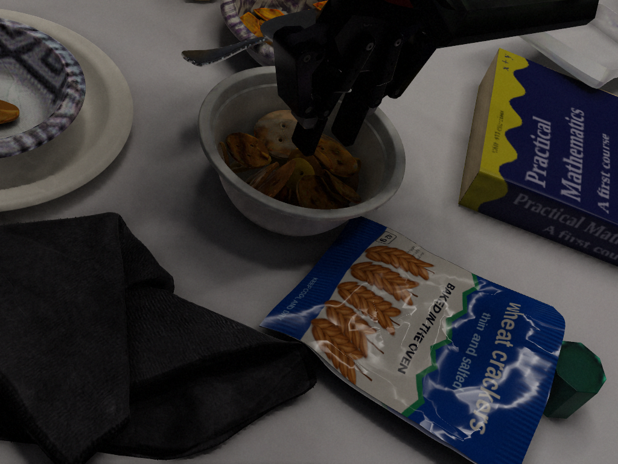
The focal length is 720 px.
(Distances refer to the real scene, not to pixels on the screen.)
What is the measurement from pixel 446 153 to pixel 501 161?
0.068 m

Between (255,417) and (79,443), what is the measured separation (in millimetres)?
106

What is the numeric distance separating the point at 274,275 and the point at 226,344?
9.7 cm

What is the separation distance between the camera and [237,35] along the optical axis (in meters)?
0.622

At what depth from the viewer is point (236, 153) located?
21.13 inches

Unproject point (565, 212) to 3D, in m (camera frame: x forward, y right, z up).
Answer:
(0.587, 0.210, 0.016)

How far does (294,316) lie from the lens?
1.535 ft

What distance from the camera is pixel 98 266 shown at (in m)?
0.439

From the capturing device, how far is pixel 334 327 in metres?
0.467

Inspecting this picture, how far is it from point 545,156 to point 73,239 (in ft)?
1.276

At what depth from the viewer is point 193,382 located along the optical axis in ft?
1.399

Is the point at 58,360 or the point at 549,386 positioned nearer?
the point at 58,360

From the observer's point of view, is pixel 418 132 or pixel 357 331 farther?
pixel 418 132

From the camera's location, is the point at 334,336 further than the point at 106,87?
No

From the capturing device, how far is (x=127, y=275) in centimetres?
45.4

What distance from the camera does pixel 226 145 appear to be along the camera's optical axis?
0.541m

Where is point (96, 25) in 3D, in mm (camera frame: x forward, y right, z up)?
(637, -188, 183)
